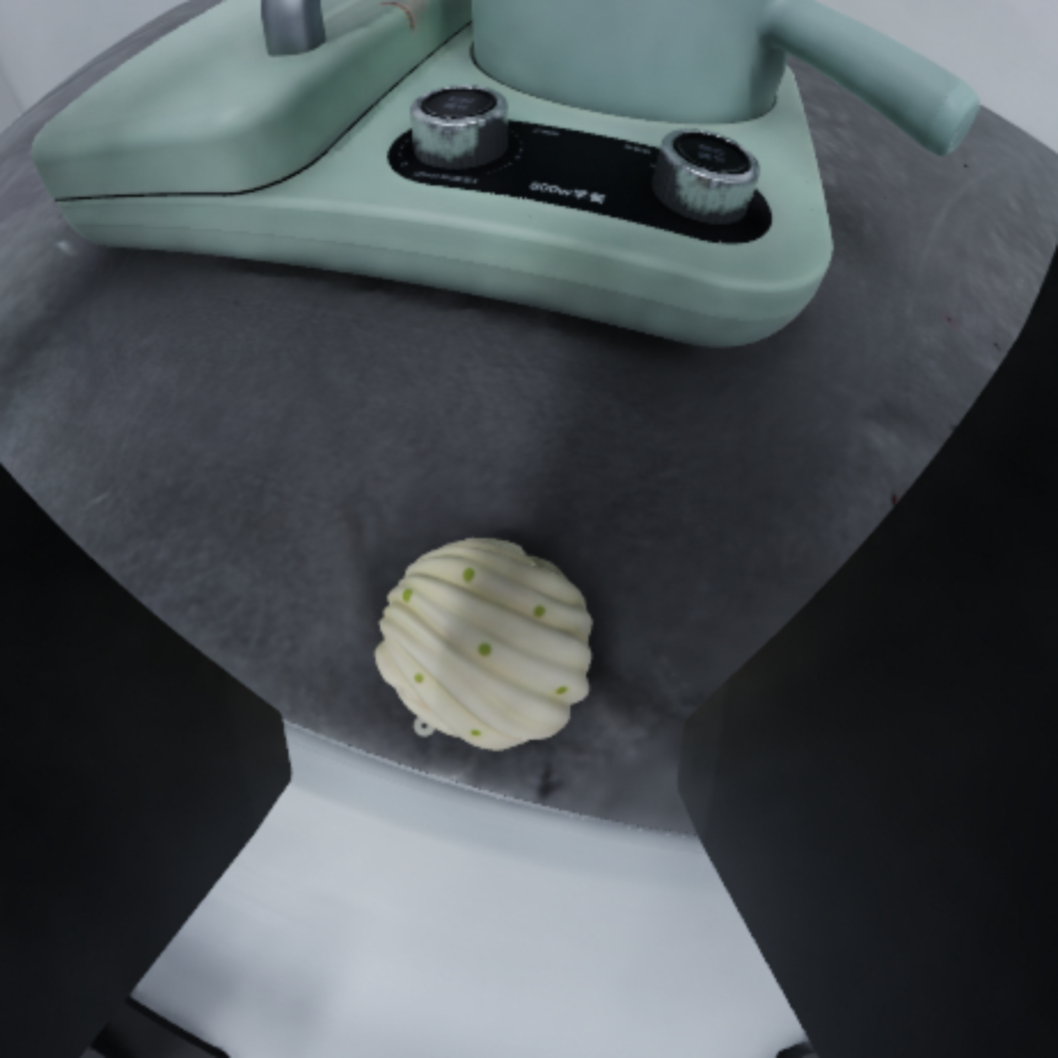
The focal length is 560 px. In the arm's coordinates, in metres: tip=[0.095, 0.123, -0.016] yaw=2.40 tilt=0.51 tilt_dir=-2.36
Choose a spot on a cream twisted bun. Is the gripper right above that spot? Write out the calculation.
Cream twisted bun: pixel (509, 619)
Where the gripper would land: (492, 745)
Offset right in the image ≈ 0.004 m
Offset up in the image ≈ 0.030 m
Image right, in the arm's axes = (cos(yaw), sin(yaw)) = (cos(2.40), sin(2.40)) = (-0.737, 0.675)
Image up, in the arm's axes = (-sin(yaw), cos(yaw)) = (-0.675, -0.737)
Move = offset right × image right + offset up × image up = 0.004 × (-0.737, 0.675) + 0.030 × (-0.675, -0.737) = (-0.023, -0.019) m
Goal = tip + move = (0.095, 0.123) + (-0.023, -0.019) = (0.072, 0.104) m
Length of the move = √((-0.023)² + (-0.019)²) = 0.030 m
Lined up (within 0.02 m)? 0.030 ≥ 0.02, so no
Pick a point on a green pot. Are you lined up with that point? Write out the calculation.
Green pot: pixel (591, 40)
Where the gripper would land: (492, 745)
Offset right in the image ≈ 0.032 m
Offset up in the image ≈ 0.221 m
Image right, in the arm's axes = (cos(yaw), sin(yaw)) = (cos(2.40), sin(2.40)) = (-0.737, 0.675)
Image up, in the arm's axes = (-sin(yaw), cos(yaw)) = (-0.675, -0.737)
Move = offset right × image right + offset up × image up = 0.032 × (-0.737, 0.675) + 0.221 × (-0.675, -0.737) = (-0.173, -0.141) m
Goal = tip + move = (0.095, 0.123) + (-0.173, -0.141) = (-0.078, -0.018) m
Length of the move = √((-0.173)² + (-0.141)²) = 0.223 m
Lined up (within 0.02 m)? 0.223 ≥ 0.02, so no
